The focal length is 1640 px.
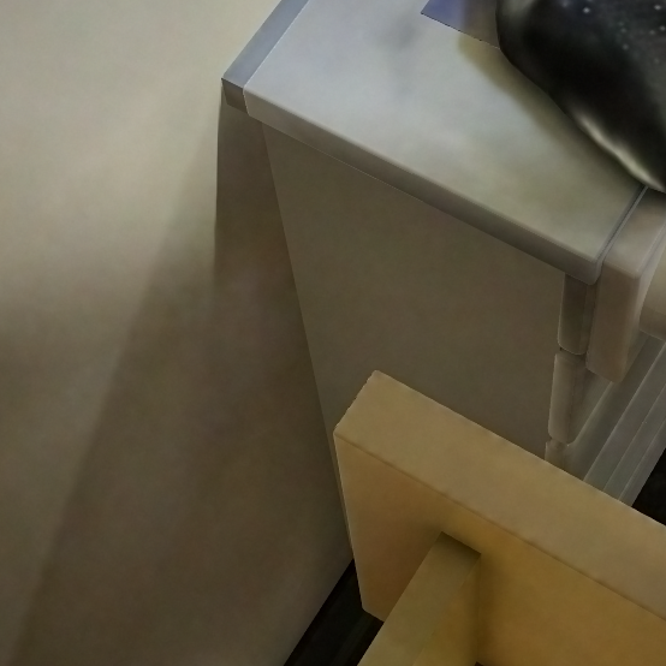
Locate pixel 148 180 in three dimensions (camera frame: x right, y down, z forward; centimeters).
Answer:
(-5.5, -4.6, 49.1)

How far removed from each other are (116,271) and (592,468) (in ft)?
0.843

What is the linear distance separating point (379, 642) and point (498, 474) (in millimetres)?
49

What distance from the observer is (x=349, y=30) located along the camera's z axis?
0.503 m

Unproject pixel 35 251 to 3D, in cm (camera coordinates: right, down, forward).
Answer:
(-8.2, -2.2, 45.1)

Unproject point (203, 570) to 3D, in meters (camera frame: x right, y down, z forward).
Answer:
(-0.057, 0.105, 0.722)

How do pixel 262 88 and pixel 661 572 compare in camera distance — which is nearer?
pixel 661 572

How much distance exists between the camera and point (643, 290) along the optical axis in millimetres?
483

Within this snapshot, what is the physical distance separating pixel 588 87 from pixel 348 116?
73 mm

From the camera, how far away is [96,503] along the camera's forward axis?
576 mm

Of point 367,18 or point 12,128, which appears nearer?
point 12,128

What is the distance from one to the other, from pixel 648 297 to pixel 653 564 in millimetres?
146

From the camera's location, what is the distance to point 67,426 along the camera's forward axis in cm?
52.4

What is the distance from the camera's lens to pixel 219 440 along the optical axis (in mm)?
658

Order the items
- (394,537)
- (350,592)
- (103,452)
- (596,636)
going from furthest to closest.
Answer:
(350,592) > (103,452) > (394,537) > (596,636)

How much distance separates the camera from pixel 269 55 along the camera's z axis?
502 millimetres

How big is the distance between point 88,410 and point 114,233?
0.236 feet

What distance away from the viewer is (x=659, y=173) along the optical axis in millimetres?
460

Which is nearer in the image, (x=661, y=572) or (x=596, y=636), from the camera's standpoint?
(x=661, y=572)

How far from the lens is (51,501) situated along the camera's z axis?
541 millimetres

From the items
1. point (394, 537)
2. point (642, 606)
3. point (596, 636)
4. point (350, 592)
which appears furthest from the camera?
point (350, 592)

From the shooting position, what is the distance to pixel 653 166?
459mm

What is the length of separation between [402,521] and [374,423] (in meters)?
0.037
